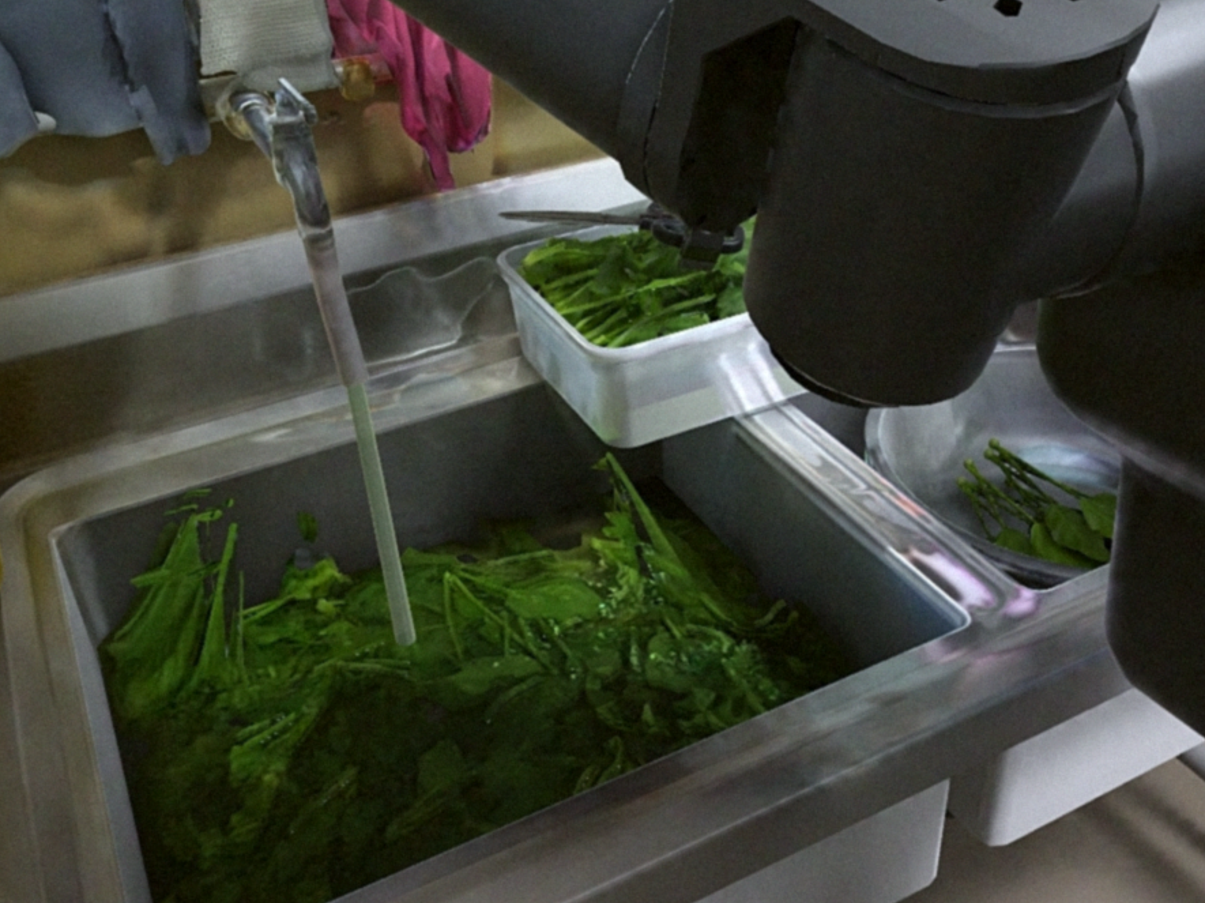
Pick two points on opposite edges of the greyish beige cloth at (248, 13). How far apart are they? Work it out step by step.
Actual size ≈ 9.3 cm
Endpoints: (200, 22), (326, 1)
Size in the image = √((326 - 200)² + (22 - 1)²) = 128 px
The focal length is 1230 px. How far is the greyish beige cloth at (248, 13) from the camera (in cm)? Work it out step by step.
Distance = focal length × actual size / size in the image = 1230 × 9.3 / 128 = 89.4 cm
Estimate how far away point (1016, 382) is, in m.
1.26
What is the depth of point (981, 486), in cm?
119.7
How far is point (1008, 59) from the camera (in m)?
0.29
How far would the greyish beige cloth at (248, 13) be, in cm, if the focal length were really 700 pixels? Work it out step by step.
Distance = focal length × actual size / size in the image = 700 × 9.3 / 128 = 50.9 cm
